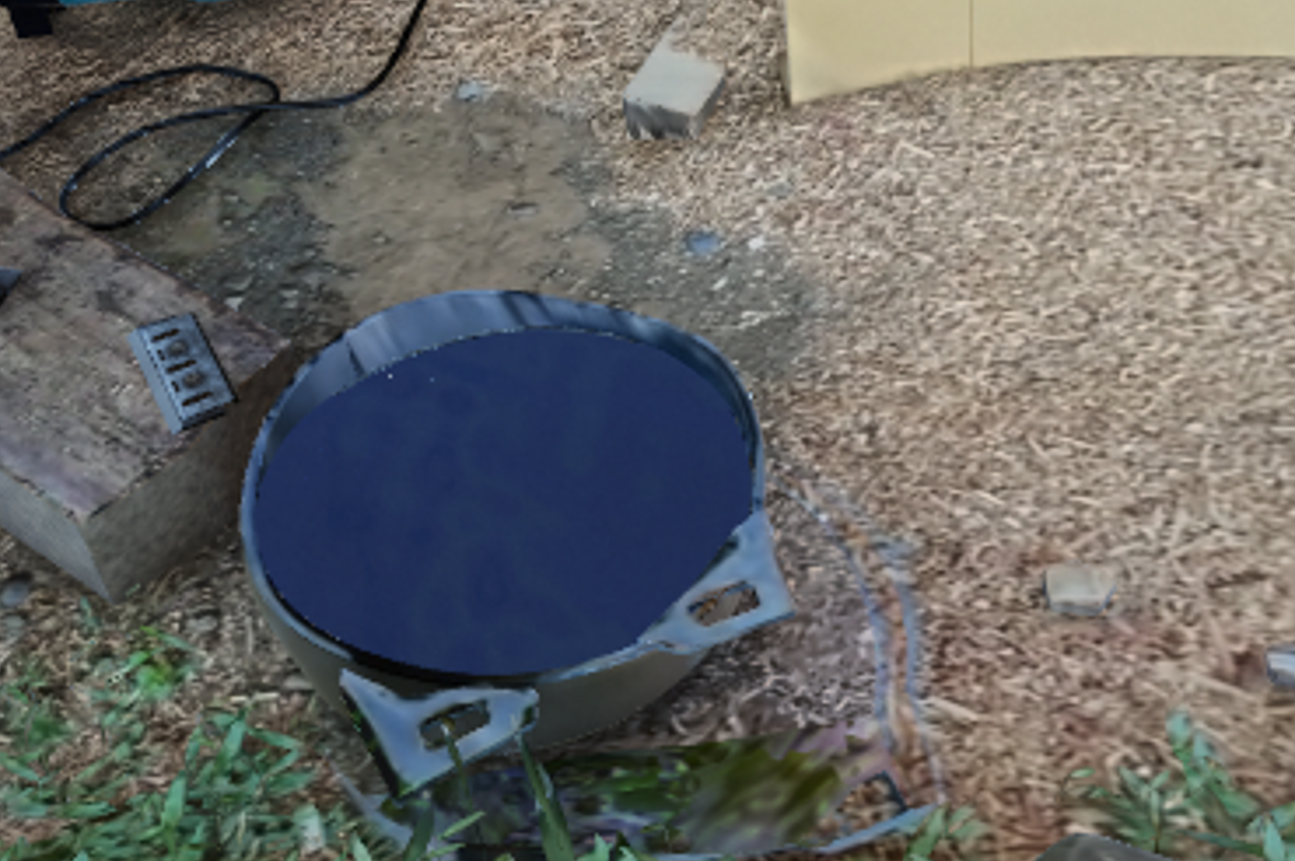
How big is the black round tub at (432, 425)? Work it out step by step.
True size: about 23.7 cm
Edges: (255, 603), (759, 425)
Size in the image = sqrt((759 - 255)^2 + (603 - 425)^2) = 535 px
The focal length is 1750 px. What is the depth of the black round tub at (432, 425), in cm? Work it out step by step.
Depth = focal length * true size / size in the image = 1750 * 23.7 / 535 = 77.5 cm
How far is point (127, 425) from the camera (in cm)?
86.4
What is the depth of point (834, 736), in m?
0.722
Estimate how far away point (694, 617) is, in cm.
67.7
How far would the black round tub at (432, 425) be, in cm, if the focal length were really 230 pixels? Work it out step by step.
Depth = focal length * true size / size in the image = 230 * 23.7 / 535 = 10.2 cm
